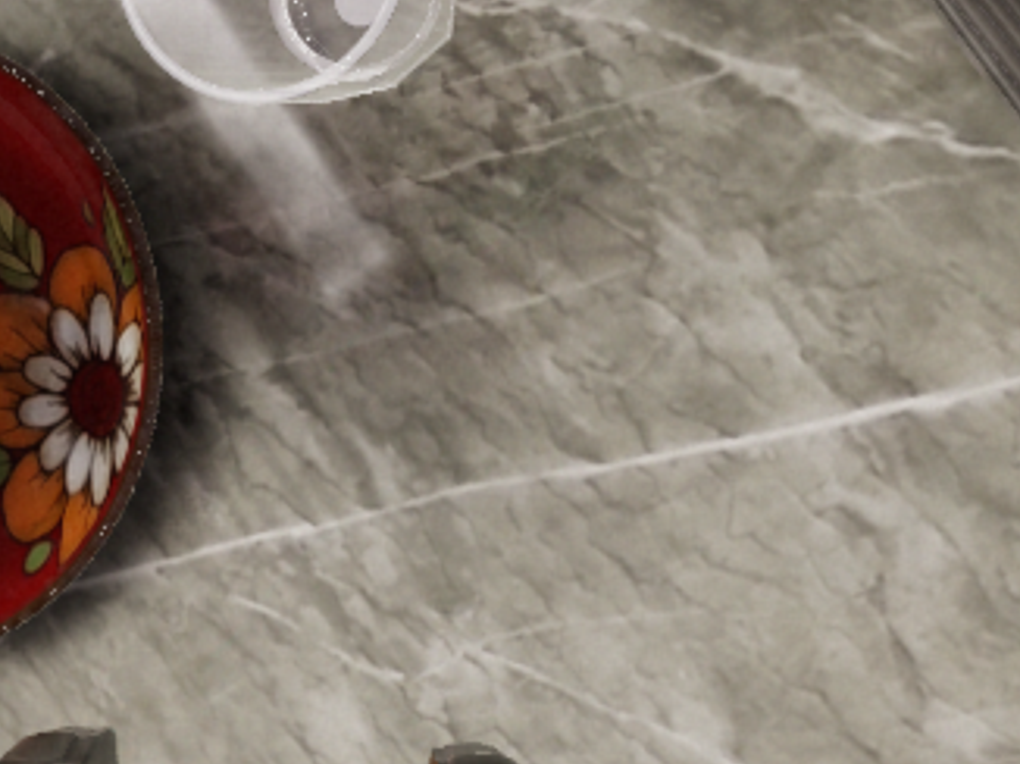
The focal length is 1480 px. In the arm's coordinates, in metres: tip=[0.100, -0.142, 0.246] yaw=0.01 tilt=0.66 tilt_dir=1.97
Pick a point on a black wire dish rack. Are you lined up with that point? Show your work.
Black wire dish rack: pixel (987, 23)
Going straight down, the gripper lands at: (685, 334)
Error right in the picture: about 0.058 m
Error up in the picture: about 0.059 m
Picture right, in the arm's axes = (cos(yaw), sin(yaw)) = (cos(0.01), sin(0.01)) = (1.000, 0.010)
Picture up, in the arm's axes = (-sin(yaw), cos(yaw)) = (-0.010, 1.000)
Move = error right * picture right + error up * picture up = 0.058 * (1.000, 0.010) + 0.059 * (-0.010, 1.000) = (0.057, 0.060) m
Target = tip + move = (0.100, -0.142) + (0.057, 0.060) = (0.157, -0.082) m
Distance to move = sqrt(0.057^2 + 0.060^2) = 0.083 m
Lined up (within 0.02 m)? 0.083 >= 0.02, so no
